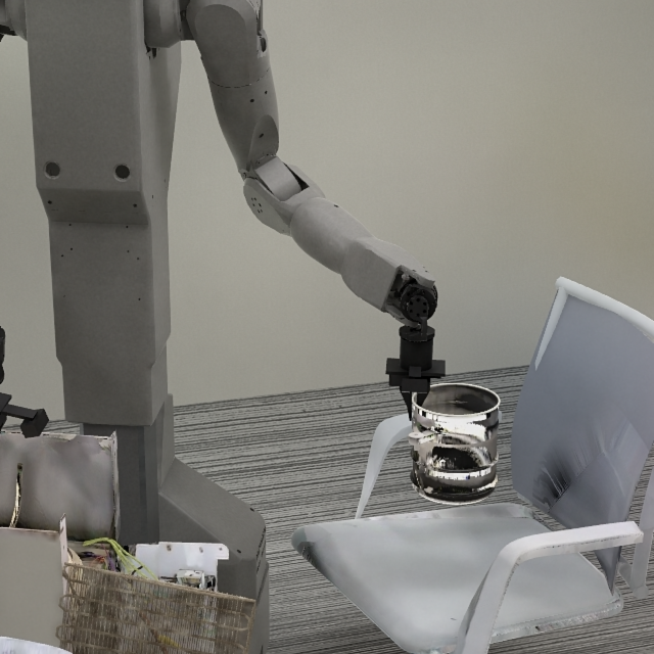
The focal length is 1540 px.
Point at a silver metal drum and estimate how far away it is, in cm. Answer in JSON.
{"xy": [461, 462], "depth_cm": 265.1}
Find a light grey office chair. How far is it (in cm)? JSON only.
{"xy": [585, 405], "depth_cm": 294.1}
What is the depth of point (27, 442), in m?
2.460
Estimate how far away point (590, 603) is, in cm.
277.2
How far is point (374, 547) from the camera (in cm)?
292.3
